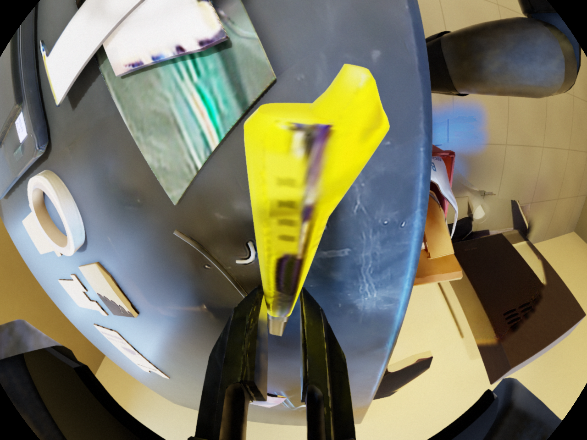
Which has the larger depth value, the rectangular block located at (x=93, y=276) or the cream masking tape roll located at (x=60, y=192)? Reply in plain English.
The rectangular block is the more distant one.

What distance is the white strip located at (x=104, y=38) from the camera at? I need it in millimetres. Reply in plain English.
It's roughly 71 mm from the lens.

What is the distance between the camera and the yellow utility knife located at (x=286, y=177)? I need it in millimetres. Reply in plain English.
Around 49 mm.

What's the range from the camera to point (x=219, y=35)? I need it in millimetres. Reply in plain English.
The camera is 79 mm from point (x=219, y=35).

